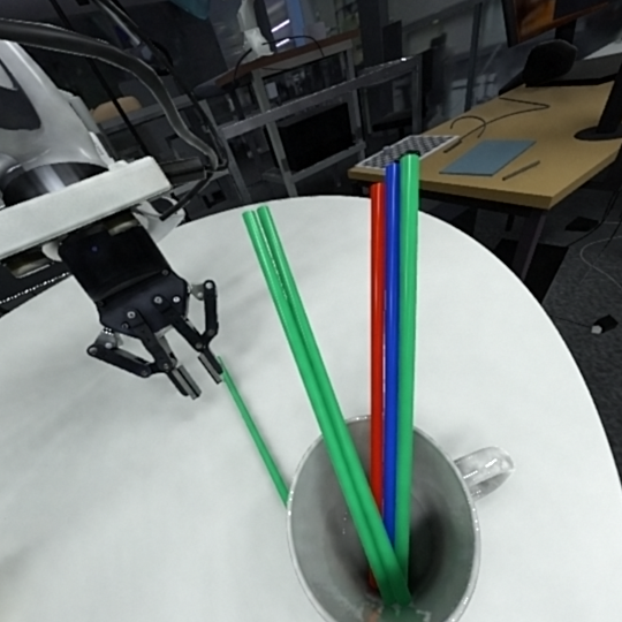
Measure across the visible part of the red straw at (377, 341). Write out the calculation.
Physical size ≈ 18.6 cm
Endpoints: (377, 507), (378, 183)
Size in the image = sqrt((378 - 377)^2 + (507 - 183)^2) = 324 px
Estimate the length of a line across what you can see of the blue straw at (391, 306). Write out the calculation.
Physical size ≈ 21.3 cm
Endpoints: (390, 541), (393, 163)
Size in the image = sqrt((393 - 390)^2 + (541 - 163)^2) = 378 px
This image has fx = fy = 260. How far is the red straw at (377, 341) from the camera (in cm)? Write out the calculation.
Distance from the camera = focal length * physical size / size in the image = 260 * 18.6 / 324 = 14.9 cm
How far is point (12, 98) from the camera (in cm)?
17.8
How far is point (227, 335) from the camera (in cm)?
40.6
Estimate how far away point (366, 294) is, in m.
0.39
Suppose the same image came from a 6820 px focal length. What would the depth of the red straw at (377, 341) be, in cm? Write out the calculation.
Distance from the camera = focal length * physical size / size in the image = 6820 * 18.6 / 324 = 391.5 cm
